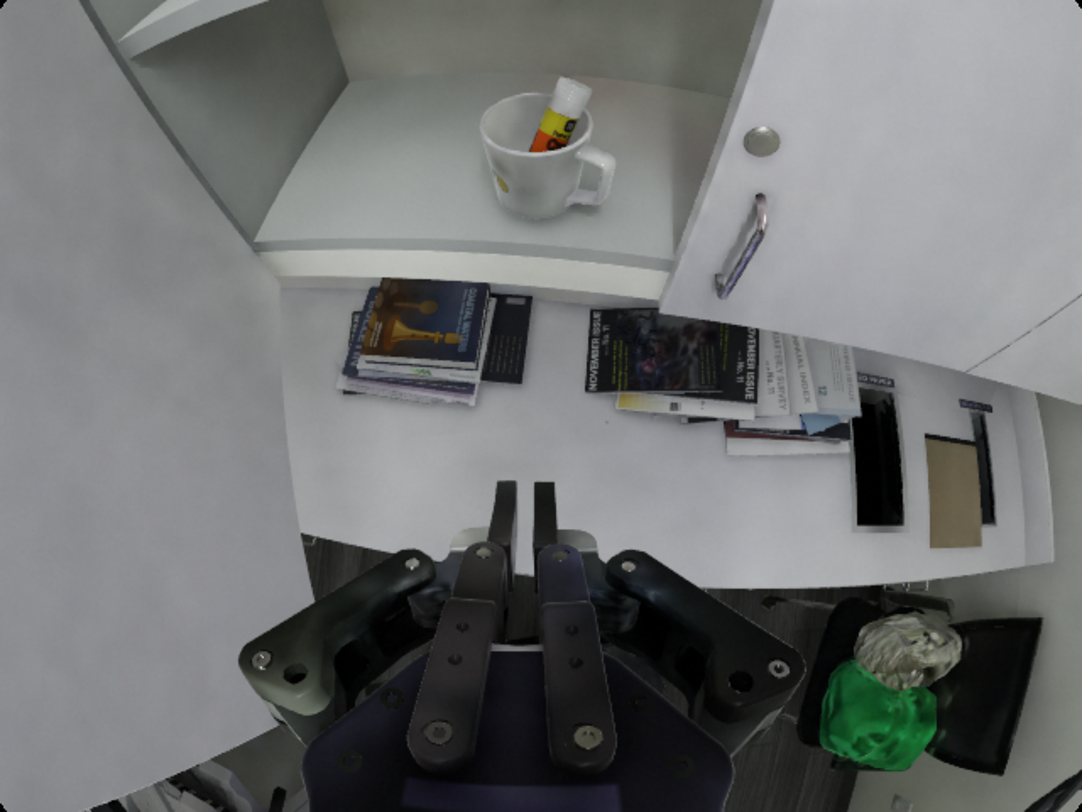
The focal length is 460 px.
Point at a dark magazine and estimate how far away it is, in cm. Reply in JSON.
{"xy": [673, 354], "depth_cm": 90.2}
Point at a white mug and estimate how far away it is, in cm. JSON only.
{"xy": [558, 178], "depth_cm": 35.0}
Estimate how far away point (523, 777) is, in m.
0.063
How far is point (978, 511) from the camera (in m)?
0.809
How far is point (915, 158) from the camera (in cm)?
20.2
